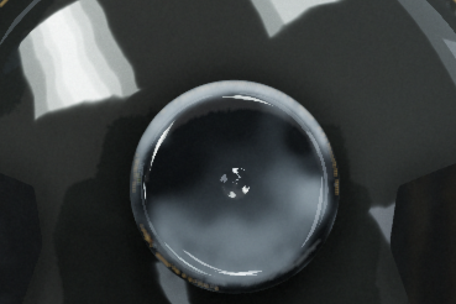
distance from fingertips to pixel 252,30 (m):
0.03
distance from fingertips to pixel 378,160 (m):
0.03
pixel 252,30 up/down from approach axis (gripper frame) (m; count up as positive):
0.02
